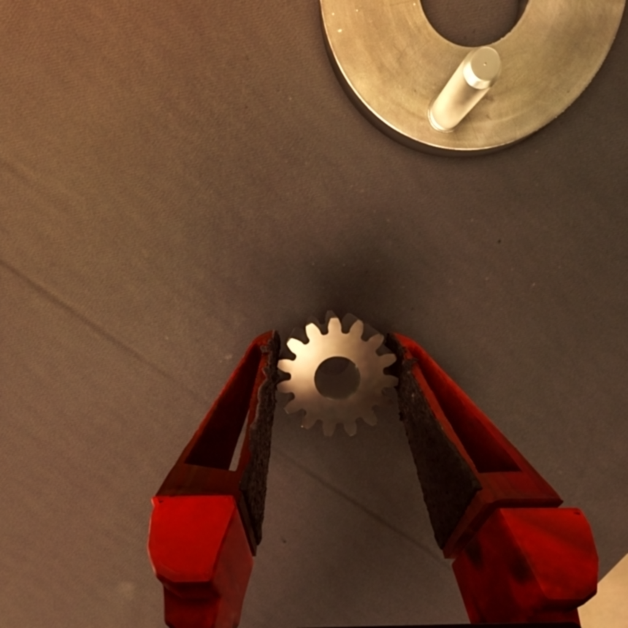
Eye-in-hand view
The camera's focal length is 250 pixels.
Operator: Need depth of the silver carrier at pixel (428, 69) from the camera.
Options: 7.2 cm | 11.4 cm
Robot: 11.4 cm
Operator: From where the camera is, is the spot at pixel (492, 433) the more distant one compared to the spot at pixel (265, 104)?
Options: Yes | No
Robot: No
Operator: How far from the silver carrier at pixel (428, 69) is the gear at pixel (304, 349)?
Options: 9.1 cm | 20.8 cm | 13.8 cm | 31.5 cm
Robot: 13.8 cm
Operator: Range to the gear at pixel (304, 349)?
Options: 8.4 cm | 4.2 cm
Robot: 8.4 cm
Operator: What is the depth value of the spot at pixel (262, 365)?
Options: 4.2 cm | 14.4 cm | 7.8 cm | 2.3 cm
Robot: 7.8 cm
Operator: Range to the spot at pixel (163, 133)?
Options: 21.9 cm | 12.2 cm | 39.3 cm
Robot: 12.2 cm
